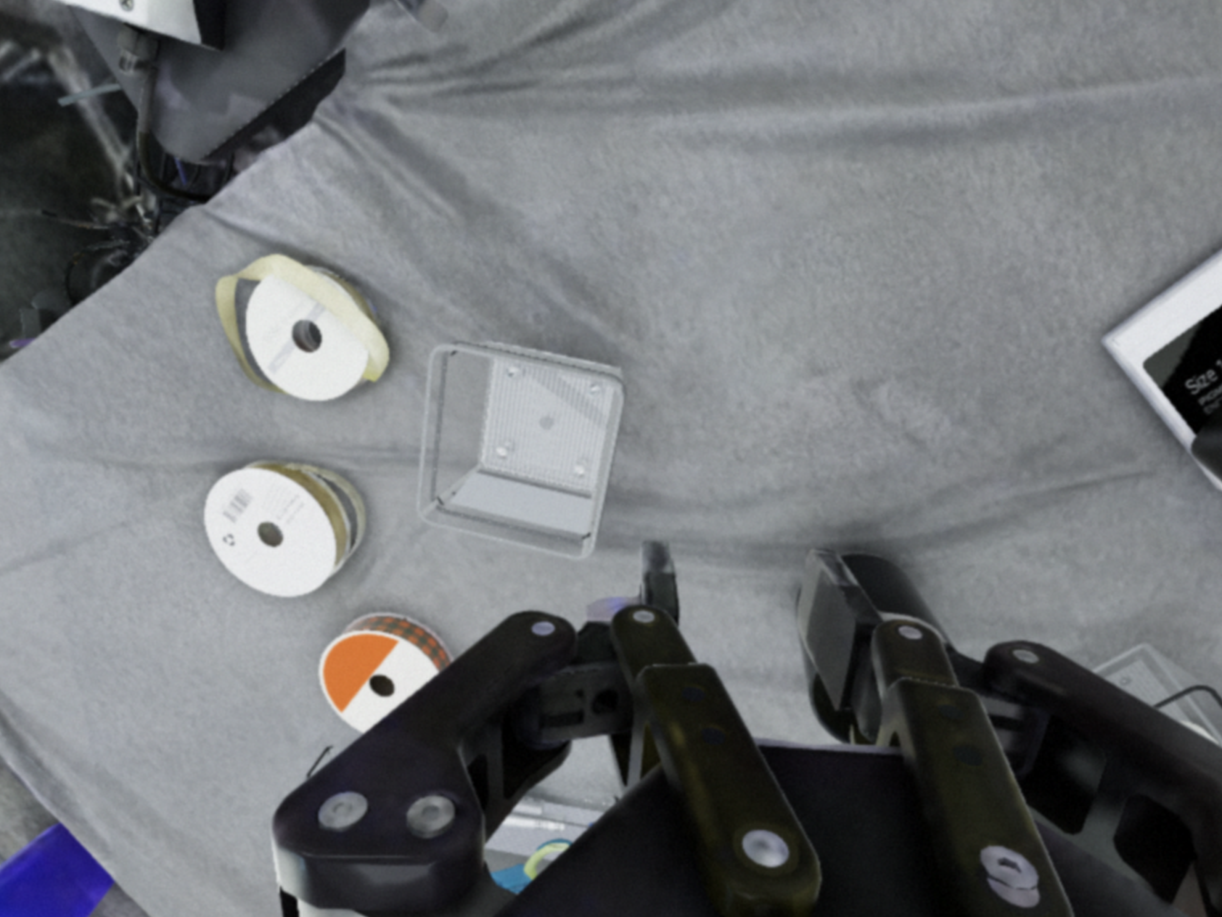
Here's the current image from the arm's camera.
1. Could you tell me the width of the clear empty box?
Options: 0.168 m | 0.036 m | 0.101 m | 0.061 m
0.101 m
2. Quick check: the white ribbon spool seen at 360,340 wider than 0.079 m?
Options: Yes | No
Yes
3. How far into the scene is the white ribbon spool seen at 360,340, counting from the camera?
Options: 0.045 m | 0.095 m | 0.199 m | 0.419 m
0.419 m
